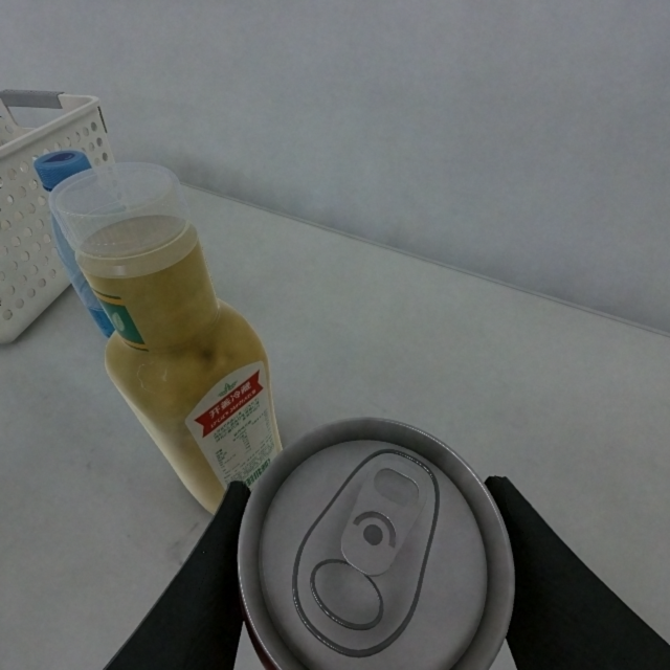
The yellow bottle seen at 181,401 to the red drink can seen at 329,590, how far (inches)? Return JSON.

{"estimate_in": 4.1}

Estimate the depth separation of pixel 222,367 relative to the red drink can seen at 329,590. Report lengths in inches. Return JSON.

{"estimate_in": 3.6}

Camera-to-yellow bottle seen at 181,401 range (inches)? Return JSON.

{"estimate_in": 6.0}

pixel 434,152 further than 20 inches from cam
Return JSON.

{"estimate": false}

